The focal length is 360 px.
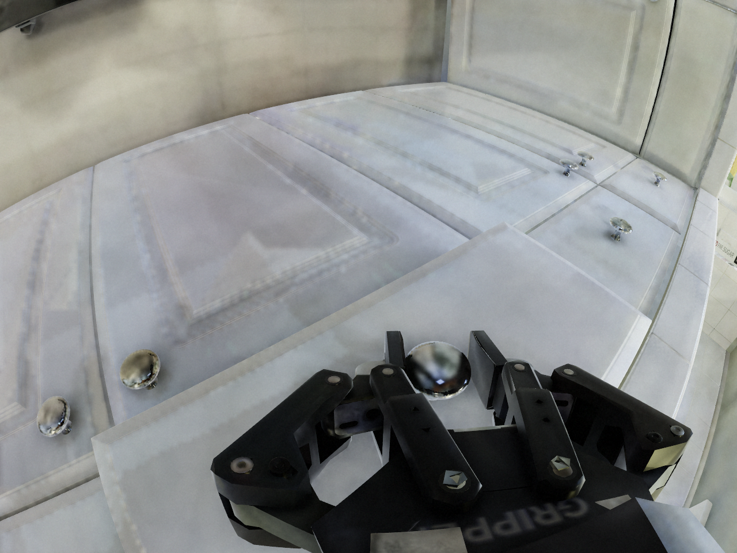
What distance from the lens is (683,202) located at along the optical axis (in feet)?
1.470

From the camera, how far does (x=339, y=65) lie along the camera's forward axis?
829 millimetres

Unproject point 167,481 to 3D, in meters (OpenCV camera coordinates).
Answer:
(-0.090, 0.092, 0.123)

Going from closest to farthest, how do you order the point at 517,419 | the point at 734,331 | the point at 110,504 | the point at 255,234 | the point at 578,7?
1. the point at 517,419
2. the point at 110,504
3. the point at 255,234
4. the point at 578,7
5. the point at 734,331

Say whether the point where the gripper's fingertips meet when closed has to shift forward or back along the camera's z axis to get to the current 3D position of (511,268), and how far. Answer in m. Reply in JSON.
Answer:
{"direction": "forward", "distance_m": 0.071}

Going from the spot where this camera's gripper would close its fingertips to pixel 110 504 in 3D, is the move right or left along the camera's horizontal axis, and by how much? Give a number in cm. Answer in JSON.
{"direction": "left", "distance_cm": 15.3}

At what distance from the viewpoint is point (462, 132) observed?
57.3 centimetres

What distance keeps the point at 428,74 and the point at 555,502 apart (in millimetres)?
1207

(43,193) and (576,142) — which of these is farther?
(576,142)

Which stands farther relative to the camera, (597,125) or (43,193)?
(597,125)

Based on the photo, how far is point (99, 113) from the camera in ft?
1.743

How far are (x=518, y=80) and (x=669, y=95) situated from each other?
0.400 metres

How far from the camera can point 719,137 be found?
1.376 feet

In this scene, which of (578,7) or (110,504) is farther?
(578,7)

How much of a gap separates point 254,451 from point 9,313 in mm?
381

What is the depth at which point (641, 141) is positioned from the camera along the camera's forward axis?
59.1 cm

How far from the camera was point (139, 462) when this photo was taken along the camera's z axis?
0.127m

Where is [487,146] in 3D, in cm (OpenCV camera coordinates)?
(19.7, -21.5, 53.7)

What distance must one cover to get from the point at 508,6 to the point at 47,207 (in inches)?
42.33

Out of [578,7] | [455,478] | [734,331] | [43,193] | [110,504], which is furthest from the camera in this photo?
[734,331]

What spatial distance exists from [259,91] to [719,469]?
1.574m

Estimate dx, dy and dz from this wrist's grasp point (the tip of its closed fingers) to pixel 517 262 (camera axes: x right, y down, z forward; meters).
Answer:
(0.076, -0.044, 0.076)

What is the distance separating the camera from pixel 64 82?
0.443 meters

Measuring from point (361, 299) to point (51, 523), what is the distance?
254 millimetres

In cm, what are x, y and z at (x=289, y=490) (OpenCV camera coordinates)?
(-1.7, 4.7, 6.7)

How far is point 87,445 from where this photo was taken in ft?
0.527

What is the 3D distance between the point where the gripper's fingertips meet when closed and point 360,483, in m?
0.071
